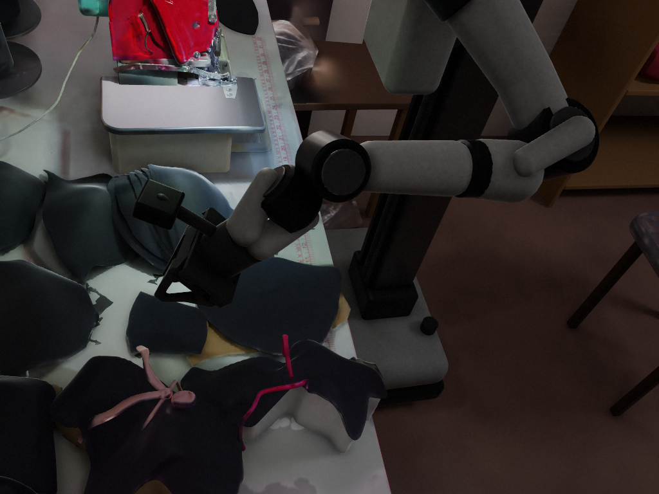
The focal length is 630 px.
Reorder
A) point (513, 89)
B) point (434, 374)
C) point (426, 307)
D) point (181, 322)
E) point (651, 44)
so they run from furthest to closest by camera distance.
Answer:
point (651, 44)
point (426, 307)
point (434, 374)
point (181, 322)
point (513, 89)

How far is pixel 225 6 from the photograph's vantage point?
4.127ft

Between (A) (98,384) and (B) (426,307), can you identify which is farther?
(B) (426,307)

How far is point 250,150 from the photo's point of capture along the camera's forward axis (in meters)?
1.010

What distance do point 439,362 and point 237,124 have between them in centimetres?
86.5

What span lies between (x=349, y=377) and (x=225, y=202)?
1.115 ft

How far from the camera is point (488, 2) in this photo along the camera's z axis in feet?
2.264

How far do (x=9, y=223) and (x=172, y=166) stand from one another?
0.234m

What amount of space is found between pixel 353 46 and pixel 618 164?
1118 millimetres

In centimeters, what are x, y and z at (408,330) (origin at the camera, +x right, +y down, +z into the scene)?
(19.5, 20.6, 155.4)

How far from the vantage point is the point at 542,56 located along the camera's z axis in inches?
28.05

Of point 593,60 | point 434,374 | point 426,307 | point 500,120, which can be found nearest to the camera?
point 434,374

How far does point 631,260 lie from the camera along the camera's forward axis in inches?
64.76

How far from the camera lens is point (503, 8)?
0.693 metres

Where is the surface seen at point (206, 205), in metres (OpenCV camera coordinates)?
(-0.168, -0.057, 0.866)

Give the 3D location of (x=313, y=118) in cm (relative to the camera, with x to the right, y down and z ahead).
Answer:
(-5.4, -44.6, 219.2)

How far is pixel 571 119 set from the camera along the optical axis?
0.703 meters

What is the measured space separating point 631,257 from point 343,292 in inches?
29.52

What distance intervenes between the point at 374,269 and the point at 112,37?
0.796m

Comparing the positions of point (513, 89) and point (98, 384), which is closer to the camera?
point (98, 384)

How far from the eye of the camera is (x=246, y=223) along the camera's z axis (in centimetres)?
64.5

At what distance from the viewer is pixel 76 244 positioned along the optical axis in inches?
31.66

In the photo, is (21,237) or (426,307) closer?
(21,237)
